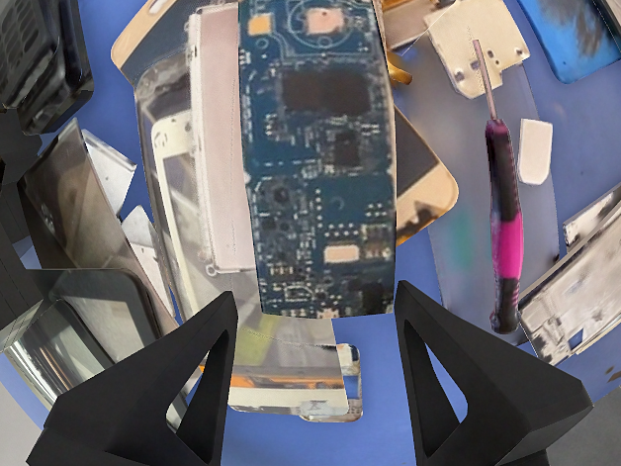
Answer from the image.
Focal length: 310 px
Question: If I'm looking through this camera, how far away is the pale rectangular plate @ [215, 49] (m)?
Answer: 0.090 metres

Question: How far back from the lens is the blue circuit board @ [309, 120] (m)?
Answer: 0.093 metres

Question: Could you check which is nearer to the camera, the point at [45, 308] or the point at [219, 73]?
Answer: The point at [219, 73]

